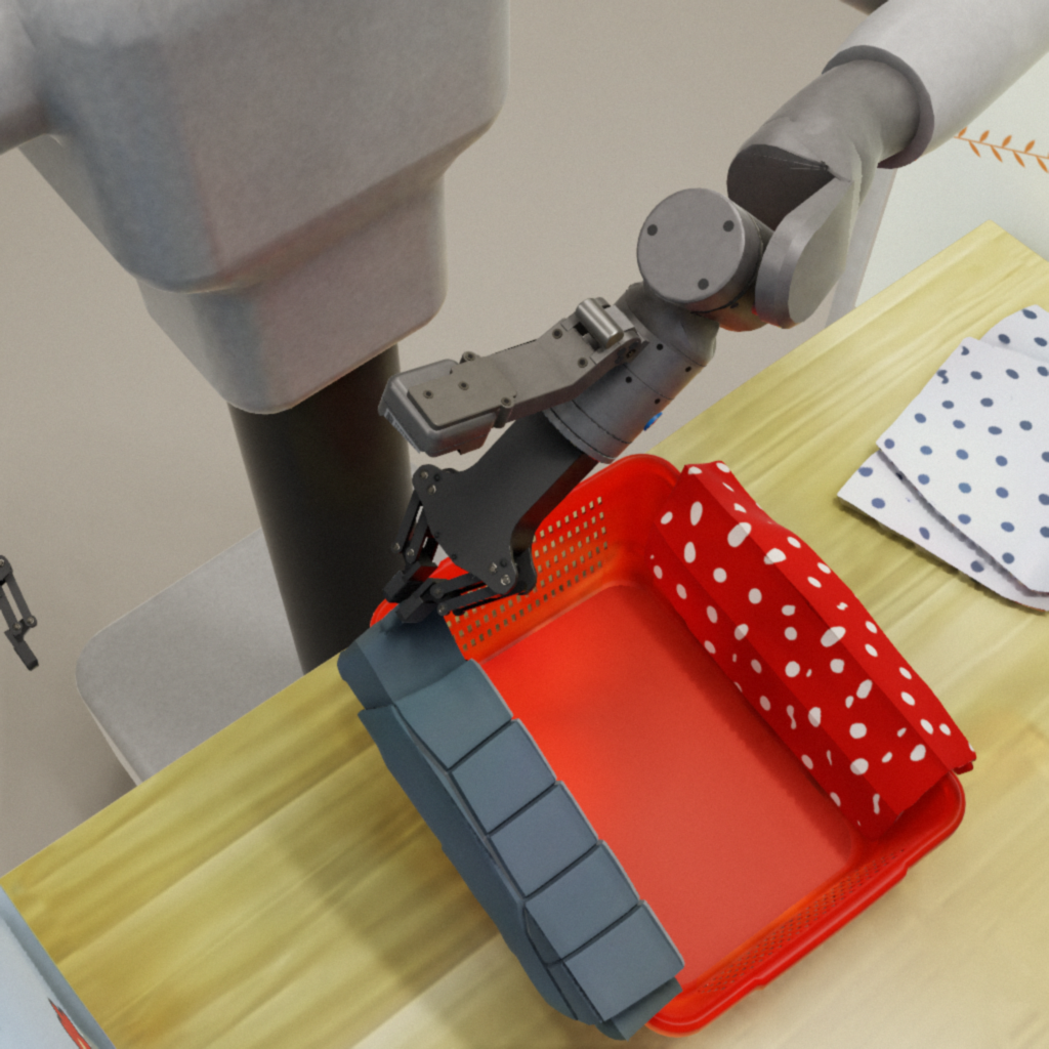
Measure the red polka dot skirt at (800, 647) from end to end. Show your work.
Real size ≈ 26.8 cm
Opposite edges: (671, 492), (923, 793)
Size in pixels = √((923 − 671)² + (793 − 492)²) = 393 px
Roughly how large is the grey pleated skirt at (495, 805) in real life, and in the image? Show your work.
Real size ≈ 27.9 cm
Opposite edges: (373, 625), (645, 1024)
Size in pixels = √((645 − 373)² + (1024 − 625)²) = 483 px
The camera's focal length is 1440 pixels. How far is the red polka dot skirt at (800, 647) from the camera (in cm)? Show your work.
Distance from the camera = focal length × real size ÷ size in pixels = 1440 × 26.8 ÷ 393 = 98.2 cm
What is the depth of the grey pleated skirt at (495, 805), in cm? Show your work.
Distance from the camera = focal length × real size ÷ size in pixels = 1440 × 27.9 ÷ 483 = 83.2 cm
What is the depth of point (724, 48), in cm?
253.2
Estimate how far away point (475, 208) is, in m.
2.330
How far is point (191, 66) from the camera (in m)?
0.656
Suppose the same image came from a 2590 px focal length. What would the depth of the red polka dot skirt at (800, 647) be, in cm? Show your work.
Distance from the camera = focal length × real size ÷ size in pixels = 2590 × 26.8 ÷ 393 = 176.6 cm
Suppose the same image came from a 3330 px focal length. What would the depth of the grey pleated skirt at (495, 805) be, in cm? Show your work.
Distance from the camera = focal length × real size ÷ size in pixels = 3330 × 27.9 ÷ 483 = 192.4 cm
